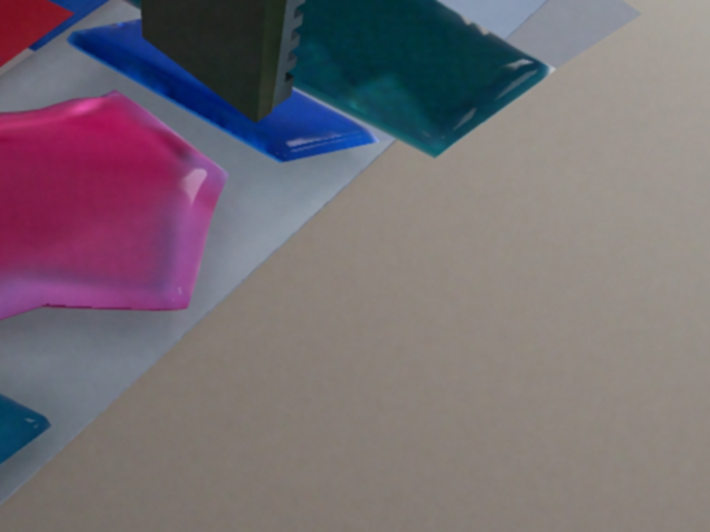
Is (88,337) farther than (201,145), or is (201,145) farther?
(201,145)

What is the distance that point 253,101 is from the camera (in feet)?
0.592

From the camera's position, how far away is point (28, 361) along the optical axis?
0.736 ft

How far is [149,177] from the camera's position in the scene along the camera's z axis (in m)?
0.241

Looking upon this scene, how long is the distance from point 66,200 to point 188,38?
0.205 ft

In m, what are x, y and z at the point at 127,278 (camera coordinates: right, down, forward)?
(-0.041, 0.002, 0.228)

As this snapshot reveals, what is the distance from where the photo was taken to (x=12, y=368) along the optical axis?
0.223 metres

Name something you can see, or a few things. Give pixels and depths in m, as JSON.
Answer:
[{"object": "pink packet", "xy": [77, 194], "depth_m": 0.235}]

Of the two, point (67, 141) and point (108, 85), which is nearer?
point (67, 141)

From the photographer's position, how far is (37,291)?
226mm

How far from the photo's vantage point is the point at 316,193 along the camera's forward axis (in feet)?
0.842

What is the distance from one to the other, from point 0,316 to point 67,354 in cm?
1.3

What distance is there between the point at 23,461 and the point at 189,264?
1.83 inches

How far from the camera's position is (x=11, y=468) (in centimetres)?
20.9

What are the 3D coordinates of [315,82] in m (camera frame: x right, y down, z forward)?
(-0.006, -0.026, 0.182)

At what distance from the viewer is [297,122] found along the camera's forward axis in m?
0.256

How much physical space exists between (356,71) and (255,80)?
0.60 inches

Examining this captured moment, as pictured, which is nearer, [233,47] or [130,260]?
[233,47]
